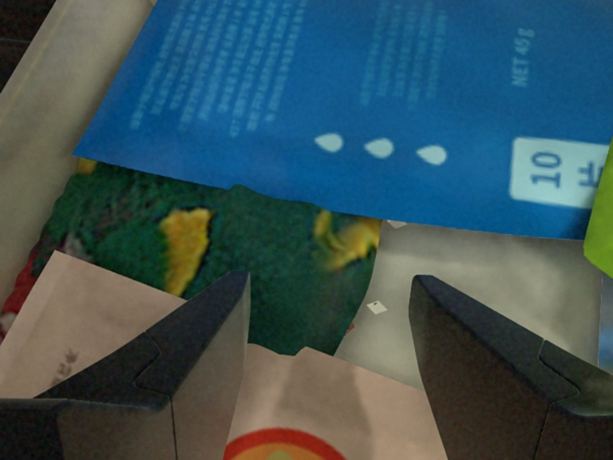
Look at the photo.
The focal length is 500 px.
**Say which is more distant from the camera: the surface at (599,394) or the surface at (502,51).**
surface at (502,51)

**Not the pixel distance, the real one: how far is the surface at (113,151) from the surface at (502,51)? Measure in centimetres. Just the number.**
12

**Judge whether the surface at (208,333) lies more than 3.9 centimetres away from the camera.**
yes

**Estimate the camera's range to the surface at (571,304). Measure in centimetres. Just the number.**
14

**Let me know the depth of the surface at (446,52). Measure in centimetres. Just the number.**
16

**what is distance of the surface at (113,151) to the camera
Measure in centimetres. Just the number.**
16

